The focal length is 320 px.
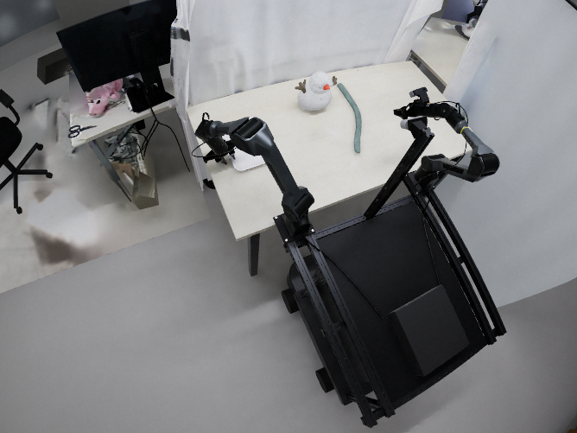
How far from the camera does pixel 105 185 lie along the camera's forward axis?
6.511 ft

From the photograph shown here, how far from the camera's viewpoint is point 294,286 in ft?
5.439

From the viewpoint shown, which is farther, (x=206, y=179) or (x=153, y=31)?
(x=206, y=179)

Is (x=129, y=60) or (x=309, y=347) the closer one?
(x=129, y=60)

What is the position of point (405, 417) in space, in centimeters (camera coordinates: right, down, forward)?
(71.2, 119.5, 155.4)

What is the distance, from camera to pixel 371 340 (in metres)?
1.037

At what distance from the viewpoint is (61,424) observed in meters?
1.280

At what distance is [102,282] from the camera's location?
1707 millimetres

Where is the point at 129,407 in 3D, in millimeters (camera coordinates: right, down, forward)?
(-883, 1085, 1419)

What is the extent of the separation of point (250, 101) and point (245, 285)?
1023 millimetres

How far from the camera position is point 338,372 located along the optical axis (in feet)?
4.709

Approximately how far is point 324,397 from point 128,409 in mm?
1119

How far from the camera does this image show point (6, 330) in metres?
1.447

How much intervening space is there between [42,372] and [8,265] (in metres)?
0.823

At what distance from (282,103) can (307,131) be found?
20.7 centimetres

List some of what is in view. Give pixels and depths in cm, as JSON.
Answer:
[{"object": "plush snowman", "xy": [307, 94], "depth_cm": 137.2}, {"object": "green scarf", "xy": [358, 143], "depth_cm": 137.7}]

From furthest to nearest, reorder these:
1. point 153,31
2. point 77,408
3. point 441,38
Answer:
point 441,38 > point 77,408 > point 153,31

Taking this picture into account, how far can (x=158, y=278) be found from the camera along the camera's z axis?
1.767 metres
